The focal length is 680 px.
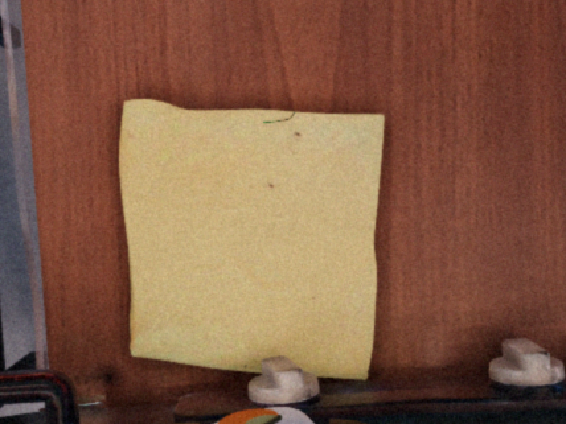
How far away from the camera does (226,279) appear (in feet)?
0.874

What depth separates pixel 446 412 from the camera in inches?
9.62

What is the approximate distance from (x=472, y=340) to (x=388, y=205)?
65 mm

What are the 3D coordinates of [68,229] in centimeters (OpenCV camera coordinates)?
(-8.7, 0.7, 27.1)

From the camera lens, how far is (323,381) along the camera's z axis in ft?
0.914

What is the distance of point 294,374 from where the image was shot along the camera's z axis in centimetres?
24.3

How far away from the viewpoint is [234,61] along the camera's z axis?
0.274 m

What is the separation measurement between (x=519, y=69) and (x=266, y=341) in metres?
0.149

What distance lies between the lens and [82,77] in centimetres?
27.0

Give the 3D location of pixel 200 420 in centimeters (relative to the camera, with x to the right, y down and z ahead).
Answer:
(-2.9, 7.4, 23.9)

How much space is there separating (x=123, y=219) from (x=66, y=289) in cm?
3.7

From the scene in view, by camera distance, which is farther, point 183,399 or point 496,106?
point 496,106

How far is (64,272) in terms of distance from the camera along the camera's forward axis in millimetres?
271

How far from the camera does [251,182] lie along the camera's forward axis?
0.266 metres

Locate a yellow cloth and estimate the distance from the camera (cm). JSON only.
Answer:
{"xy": [302, 276], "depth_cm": 26.8}
